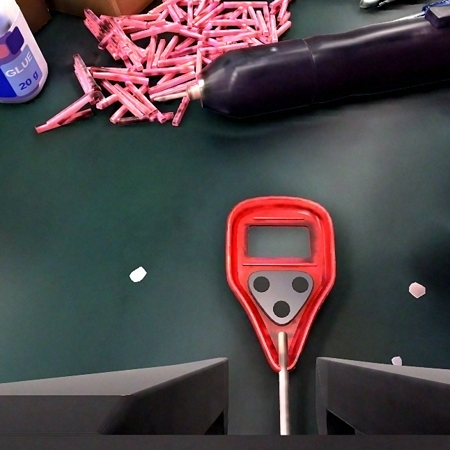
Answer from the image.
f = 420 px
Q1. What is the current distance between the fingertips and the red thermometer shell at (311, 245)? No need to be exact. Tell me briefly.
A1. Approximately 8 cm.

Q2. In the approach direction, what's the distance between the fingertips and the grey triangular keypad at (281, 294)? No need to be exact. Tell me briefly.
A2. Estimated 6 cm.

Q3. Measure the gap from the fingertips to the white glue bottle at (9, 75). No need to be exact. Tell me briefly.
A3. Distance is 19 cm.

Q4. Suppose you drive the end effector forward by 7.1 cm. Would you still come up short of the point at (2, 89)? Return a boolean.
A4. True

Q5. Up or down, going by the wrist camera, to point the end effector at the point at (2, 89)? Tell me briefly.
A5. Camera frame says up.

